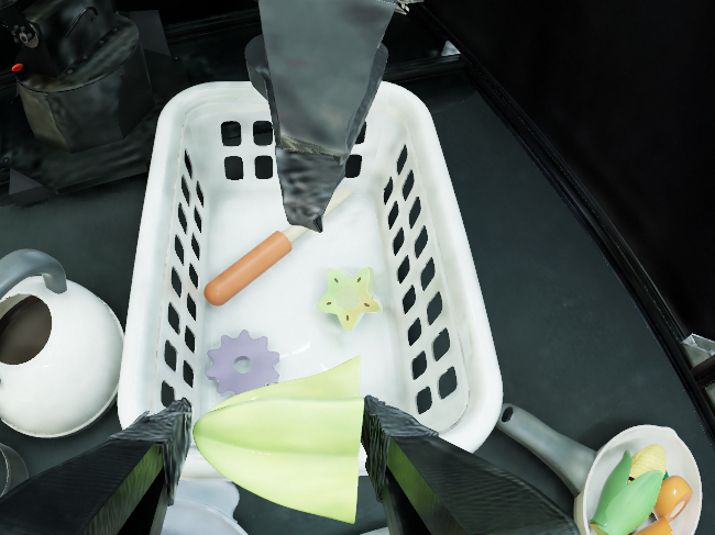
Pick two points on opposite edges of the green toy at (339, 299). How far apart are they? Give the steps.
Real span ≈ 4.3 cm
Endpoints: (319, 300), (378, 298)
Apparent span = sqrt((378 - 319)^2 + (300 - 298)^2) = 59 px
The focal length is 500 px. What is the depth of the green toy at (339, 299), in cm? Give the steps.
Distance from the camera = focal length * real span / apparent span = 500 * 4.3 / 59 = 36.4 cm
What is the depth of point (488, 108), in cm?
53.1
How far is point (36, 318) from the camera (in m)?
0.371
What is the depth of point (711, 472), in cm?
28.0
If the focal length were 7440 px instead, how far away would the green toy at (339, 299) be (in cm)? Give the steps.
Distance from the camera = focal length * real span / apparent span = 7440 * 4.3 / 59 = 542.2 cm
